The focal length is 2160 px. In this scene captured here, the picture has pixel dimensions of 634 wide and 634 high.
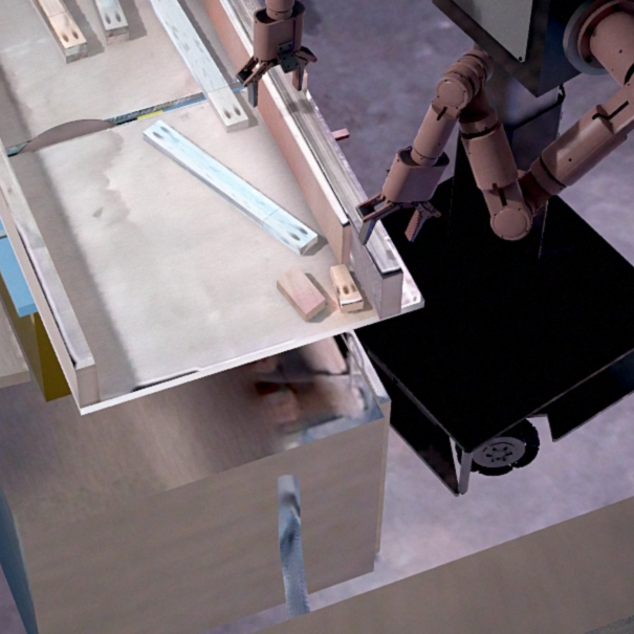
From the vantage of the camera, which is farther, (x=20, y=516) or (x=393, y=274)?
(x=20, y=516)

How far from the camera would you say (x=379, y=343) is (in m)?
4.298

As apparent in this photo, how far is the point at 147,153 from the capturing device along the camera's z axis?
382.8cm

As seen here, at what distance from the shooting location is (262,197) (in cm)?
374.0

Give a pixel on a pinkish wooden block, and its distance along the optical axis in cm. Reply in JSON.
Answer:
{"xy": [296, 296], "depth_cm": 360.4}

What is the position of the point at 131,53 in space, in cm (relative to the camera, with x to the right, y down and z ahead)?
(-34.2, -48.5, 398.1)

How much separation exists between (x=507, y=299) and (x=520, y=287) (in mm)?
34

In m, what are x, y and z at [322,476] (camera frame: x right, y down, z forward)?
(0.010, 0.294, 3.980)

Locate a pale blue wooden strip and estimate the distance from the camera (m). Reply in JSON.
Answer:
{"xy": [237, 193], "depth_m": 3.746}

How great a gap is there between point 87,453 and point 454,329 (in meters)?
0.858

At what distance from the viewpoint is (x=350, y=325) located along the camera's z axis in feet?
11.818

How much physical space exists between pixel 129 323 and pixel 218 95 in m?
0.522

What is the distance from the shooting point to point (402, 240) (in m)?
4.462

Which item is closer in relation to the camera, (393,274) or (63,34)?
(393,274)

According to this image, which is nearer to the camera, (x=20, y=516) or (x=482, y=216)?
(x=20, y=516)

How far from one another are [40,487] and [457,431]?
846 mm

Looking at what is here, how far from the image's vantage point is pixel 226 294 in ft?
11.919

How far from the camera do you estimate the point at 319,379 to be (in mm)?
3961

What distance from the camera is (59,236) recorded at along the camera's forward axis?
3707 mm
